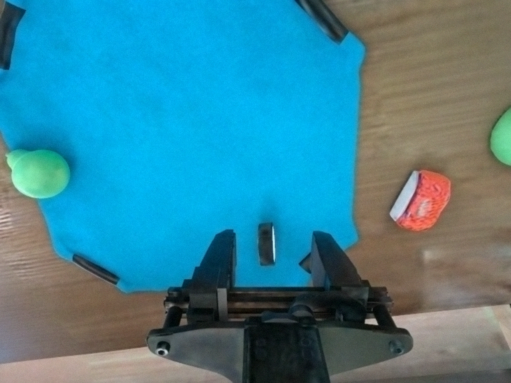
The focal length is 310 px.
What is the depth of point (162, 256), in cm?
32.9
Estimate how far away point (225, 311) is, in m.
0.14
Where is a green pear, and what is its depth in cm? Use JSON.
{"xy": [32, 167], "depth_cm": 24.6}
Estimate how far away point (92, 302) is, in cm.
36.4
